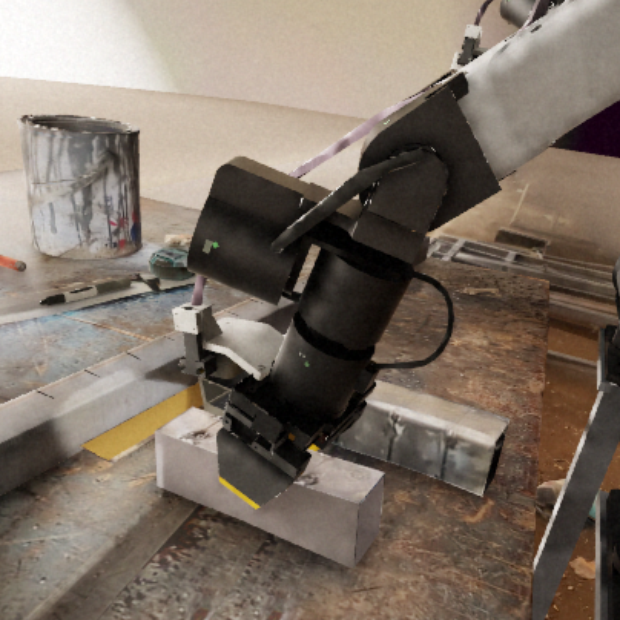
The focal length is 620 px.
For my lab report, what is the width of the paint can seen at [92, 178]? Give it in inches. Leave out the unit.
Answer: 6.7
